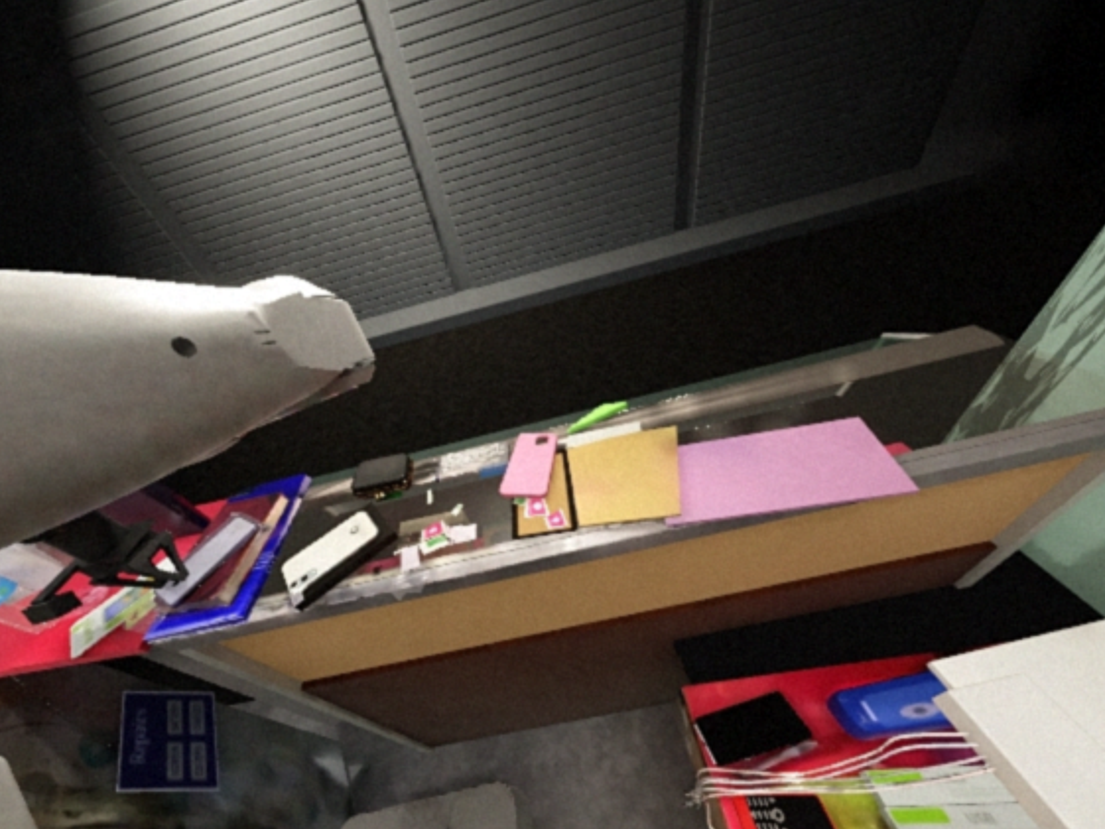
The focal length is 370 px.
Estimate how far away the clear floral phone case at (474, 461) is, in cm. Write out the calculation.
Real size ≈ 13.9 cm
Endpoints: (437, 470), (509, 453)
Size in pixels = √((509 − 437)² + (470 − 453)²) = 74 px
Distance from the camera = focal length × real size / size in pixels = 370 × 13.9 / 74 = 69.5 cm
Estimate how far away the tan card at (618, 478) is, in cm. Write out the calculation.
Real size ≈ 16.3 cm
Endpoints: (573, 485), (679, 470)
Size in pixels = √((679 − 573)² + (485 − 470)²) = 107 px
Distance from the camera = focal length × real size / size in pixels = 370 × 16.3 / 107 = 56.4 cm
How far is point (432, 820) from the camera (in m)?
0.990
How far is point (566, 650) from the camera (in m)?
0.810
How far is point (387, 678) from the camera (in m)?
0.804
